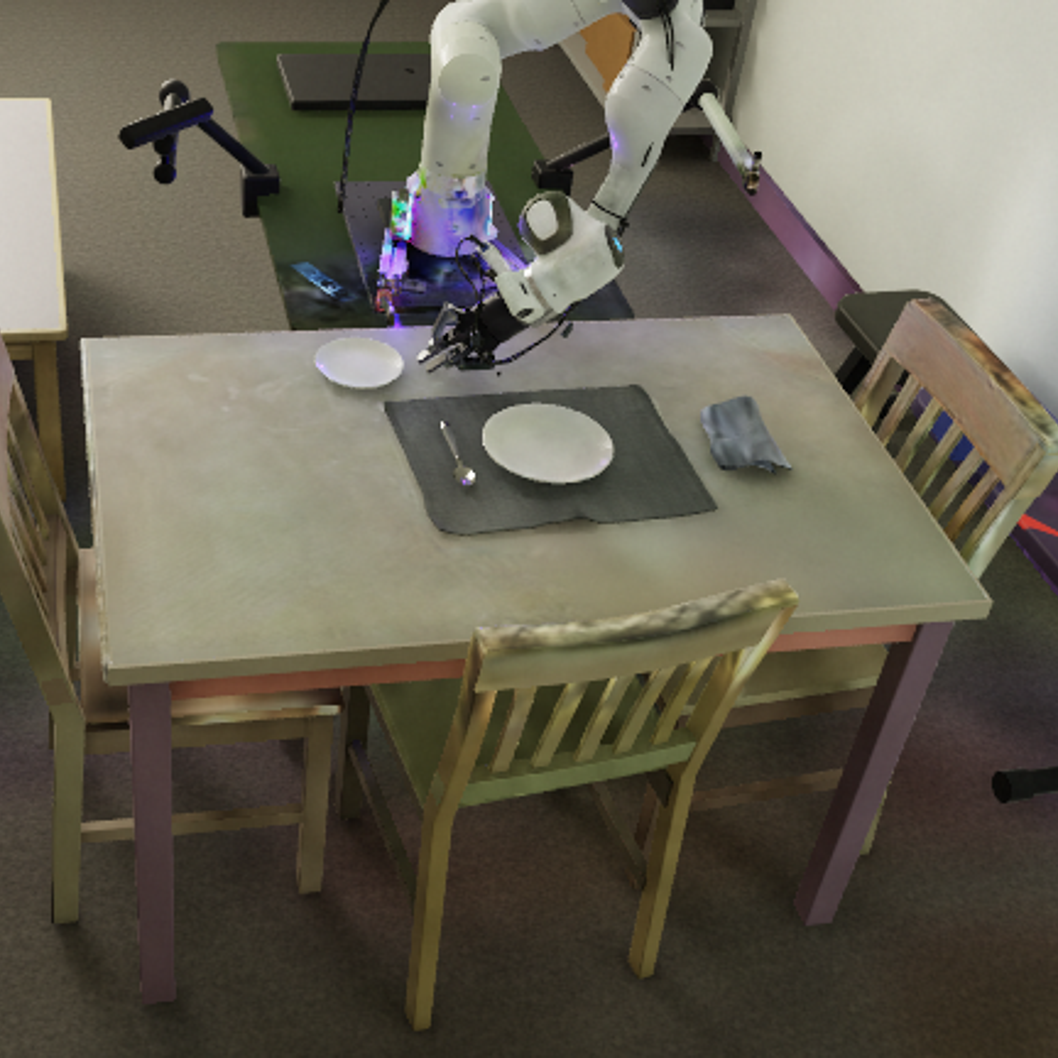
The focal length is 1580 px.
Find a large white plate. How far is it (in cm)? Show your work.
Pixel: (557, 454)
Edges: (483, 443), (611, 443)
Apparent size = 611 − 483 = 128 px
Physical size ≈ 19.5 cm
Depth = focal length × physical size ÷ apparent size = 1580 × 19.5 ÷ 128 = 240.7 cm
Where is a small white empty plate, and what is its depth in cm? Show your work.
Pixel: (348, 356)
Edges: (316, 363), (404, 363)
Apparent size = 404 − 316 = 88 px
Physical size ≈ 13.9 cm
Depth = focal length × physical size ÷ apparent size = 1580 × 13.9 ÷ 88 = 249.6 cm
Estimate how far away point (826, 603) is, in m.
2.16
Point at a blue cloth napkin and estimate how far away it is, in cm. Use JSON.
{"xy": [740, 434], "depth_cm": 238.8}
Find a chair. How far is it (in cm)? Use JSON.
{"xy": [45, 574], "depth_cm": 238.0}
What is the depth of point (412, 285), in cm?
273.4
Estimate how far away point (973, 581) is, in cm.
222.3
